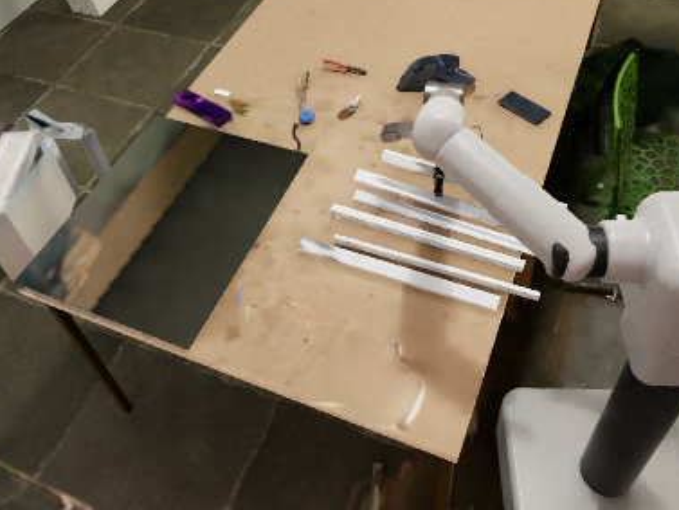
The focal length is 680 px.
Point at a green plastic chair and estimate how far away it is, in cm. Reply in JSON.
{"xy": [627, 134], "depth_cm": 218.6}
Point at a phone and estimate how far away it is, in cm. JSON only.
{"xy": [528, 112], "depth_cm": 193.2}
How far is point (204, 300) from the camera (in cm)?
160.4
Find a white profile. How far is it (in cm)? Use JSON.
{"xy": [443, 224], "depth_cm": 168.5}
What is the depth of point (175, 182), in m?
1.874
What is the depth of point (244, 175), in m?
1.869
